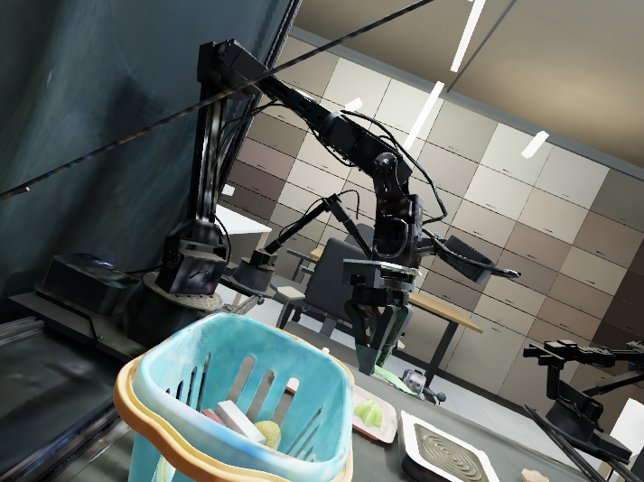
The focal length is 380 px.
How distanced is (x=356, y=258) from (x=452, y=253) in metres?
1.815

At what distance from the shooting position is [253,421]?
515 millimetres

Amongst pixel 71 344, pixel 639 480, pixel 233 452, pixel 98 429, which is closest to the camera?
pixel 233 452

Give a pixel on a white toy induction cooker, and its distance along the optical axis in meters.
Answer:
(454, 467), 0.560 meters

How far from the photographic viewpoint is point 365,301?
1.305 feet

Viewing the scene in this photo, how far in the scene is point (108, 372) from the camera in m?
0.482

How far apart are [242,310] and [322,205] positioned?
36.6cm

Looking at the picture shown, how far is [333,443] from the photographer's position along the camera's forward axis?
0.320m

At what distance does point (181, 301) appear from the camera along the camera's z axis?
519 mm

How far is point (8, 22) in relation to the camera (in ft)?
1.048

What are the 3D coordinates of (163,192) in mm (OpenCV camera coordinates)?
(-333, -102, 802)

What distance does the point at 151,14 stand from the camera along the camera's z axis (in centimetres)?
59.8

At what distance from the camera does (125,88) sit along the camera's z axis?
0.621 metres

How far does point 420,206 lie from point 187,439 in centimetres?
31.5

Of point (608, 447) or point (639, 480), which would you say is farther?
point (608, 447)

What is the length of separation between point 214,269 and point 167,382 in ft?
0.810

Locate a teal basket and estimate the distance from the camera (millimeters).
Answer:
(139, 393), 274 millimeters

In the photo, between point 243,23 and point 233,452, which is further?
point 243,23

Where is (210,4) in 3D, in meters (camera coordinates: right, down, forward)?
(-0.203, -0.432, 0.695)
